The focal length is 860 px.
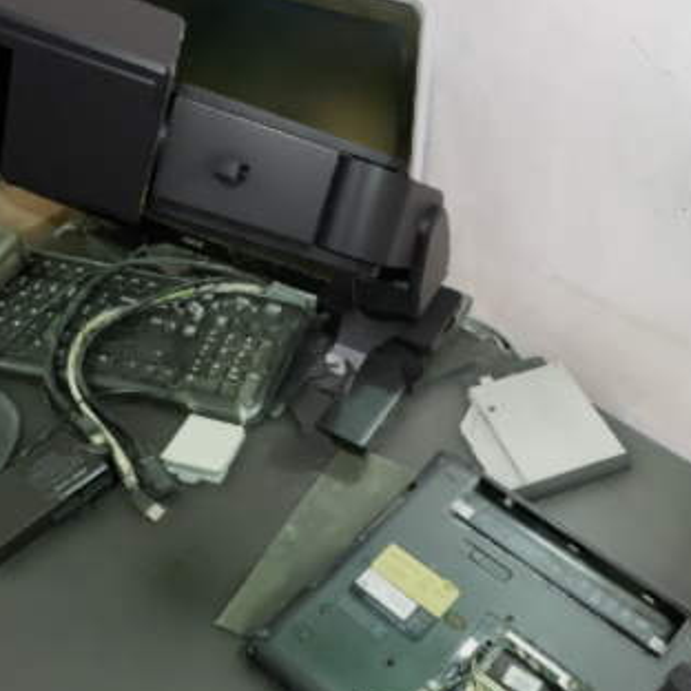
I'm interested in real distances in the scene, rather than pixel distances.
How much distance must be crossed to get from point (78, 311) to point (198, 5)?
0.328 metres

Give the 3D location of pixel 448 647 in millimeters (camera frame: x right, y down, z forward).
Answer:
(78, 228, 625)

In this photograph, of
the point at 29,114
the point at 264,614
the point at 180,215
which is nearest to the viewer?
the point at 29,114

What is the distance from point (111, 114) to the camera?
492 millimetres

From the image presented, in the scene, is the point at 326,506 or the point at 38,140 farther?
the point at 326,506

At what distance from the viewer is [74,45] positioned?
47.2 centimetres

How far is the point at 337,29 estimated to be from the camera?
2.340 feet

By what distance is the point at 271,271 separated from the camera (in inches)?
35.20

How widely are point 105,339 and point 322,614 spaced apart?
38.9cm

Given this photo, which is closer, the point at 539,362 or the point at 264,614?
the point at 264,614

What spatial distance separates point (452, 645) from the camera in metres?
0.626

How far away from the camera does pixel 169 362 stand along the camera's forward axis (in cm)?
87.2

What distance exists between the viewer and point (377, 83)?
0.722 metres

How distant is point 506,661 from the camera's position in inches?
24.71

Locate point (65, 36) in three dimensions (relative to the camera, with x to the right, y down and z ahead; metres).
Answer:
(-0.141, -0.154, 0.470)

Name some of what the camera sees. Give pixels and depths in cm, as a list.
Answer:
- black keyboard (224,359): 86.5 cm

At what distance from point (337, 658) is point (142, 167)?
368 millimetres

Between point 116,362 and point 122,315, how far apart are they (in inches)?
1.99
